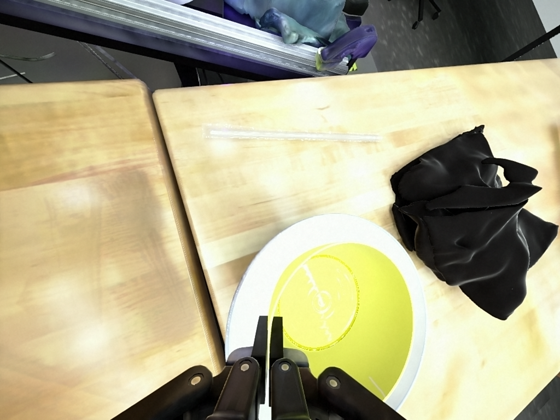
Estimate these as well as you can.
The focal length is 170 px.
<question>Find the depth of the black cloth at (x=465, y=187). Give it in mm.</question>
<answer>206 mm</answer>
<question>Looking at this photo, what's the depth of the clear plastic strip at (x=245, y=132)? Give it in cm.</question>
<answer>19.6 cm</answer>
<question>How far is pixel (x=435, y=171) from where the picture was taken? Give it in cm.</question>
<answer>21.7 cm</answer>
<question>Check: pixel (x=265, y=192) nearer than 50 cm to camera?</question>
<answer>Yes</answer>
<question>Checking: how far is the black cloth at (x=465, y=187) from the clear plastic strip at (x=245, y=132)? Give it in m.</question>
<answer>0.276 m</answer>
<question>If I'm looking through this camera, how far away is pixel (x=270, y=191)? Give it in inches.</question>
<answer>8.1 in</answer>
